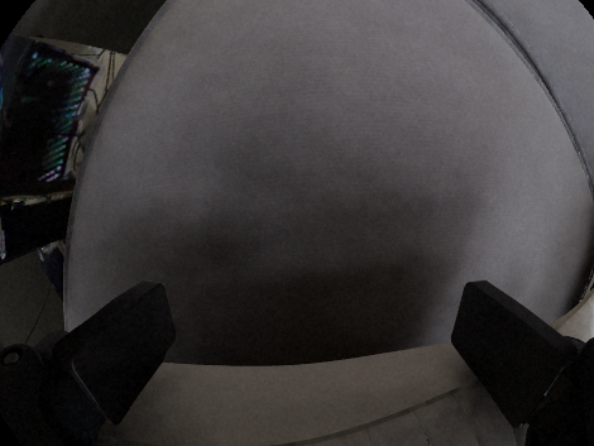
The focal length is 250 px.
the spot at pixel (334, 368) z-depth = 2.9 in
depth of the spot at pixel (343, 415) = 1.7 in
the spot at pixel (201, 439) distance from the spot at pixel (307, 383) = 1.5 in
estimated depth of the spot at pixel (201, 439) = 1.4 in
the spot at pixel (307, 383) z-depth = 2.5 in
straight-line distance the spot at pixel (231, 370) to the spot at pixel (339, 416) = 1.9 in
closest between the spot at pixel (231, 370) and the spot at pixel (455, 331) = the spot at pixel (455, 331)
